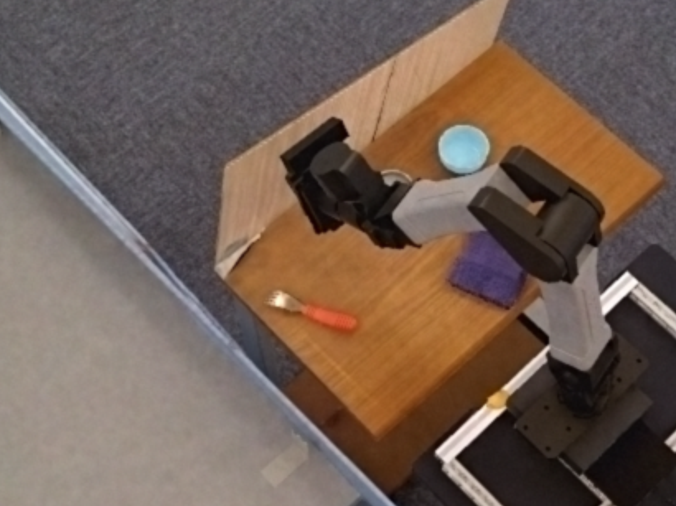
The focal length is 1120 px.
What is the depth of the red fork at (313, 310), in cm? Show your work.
Actual size ≈ 13.6 cm
Edges: (268, 295), (355, 325)
Apparent size = sqrt((355 - 268)^2 + (325 - 295)^2) = 92 px
Distance = focal length * actual size / apparent size = 1120 * 13.6 / 92 = 165.6 cm
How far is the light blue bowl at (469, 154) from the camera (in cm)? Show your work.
Actual size ≈ 7.7 cm
Edges: (438, 149), (489, 149)
Apparent size = 489 - 438 = 51 px
Distance = focal length * actual size / apparent size = 1120 * 7.7 / 51 = 169.1 cm
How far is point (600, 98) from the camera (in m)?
2.584
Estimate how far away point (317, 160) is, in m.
1.408
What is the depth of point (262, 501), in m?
1.496
